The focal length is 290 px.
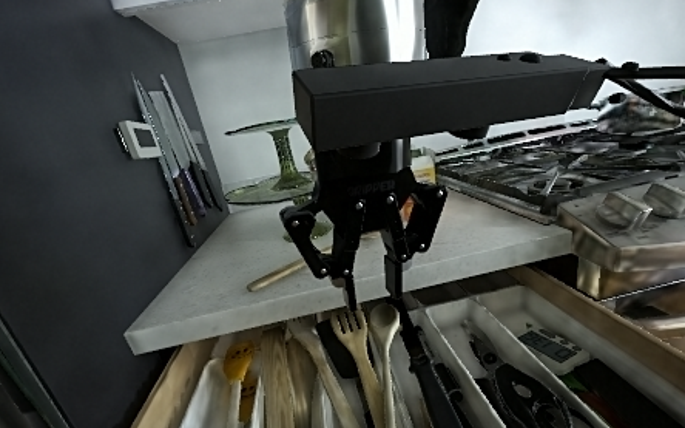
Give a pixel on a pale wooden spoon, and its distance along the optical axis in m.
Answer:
[383,322], 0.479 m

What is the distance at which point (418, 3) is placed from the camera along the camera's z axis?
0.557 ft

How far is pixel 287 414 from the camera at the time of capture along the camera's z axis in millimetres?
371

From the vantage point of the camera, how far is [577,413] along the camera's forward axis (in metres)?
0.31

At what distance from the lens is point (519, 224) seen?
0.50m

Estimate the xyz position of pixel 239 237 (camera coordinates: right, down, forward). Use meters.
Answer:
(-0.256, 0.059, 0.722)

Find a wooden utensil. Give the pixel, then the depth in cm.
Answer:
[360, 348], 42.7 cm

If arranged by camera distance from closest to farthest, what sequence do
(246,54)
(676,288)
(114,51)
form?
(676,288) → (114,51) → (246,54)

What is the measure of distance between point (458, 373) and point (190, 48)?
105.1 cm

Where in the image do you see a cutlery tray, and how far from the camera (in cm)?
(512,315), 51.4 cm

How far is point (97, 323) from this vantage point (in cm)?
35.9

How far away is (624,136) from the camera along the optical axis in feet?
2.66

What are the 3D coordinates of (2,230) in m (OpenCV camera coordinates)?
(-0.329, 0.017, 0.277)

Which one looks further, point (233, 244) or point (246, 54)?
point (246, 54)

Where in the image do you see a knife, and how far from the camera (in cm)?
(216,198), 85.5 cm

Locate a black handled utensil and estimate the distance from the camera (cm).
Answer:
(442, 416), 30.6 cm

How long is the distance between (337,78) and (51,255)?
1.294 ft

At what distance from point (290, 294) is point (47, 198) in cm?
31.0

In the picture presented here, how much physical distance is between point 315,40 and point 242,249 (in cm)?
53.9

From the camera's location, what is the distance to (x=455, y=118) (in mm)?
128

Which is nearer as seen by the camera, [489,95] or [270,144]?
[489,95]

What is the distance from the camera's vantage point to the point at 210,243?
71.7 centimetres
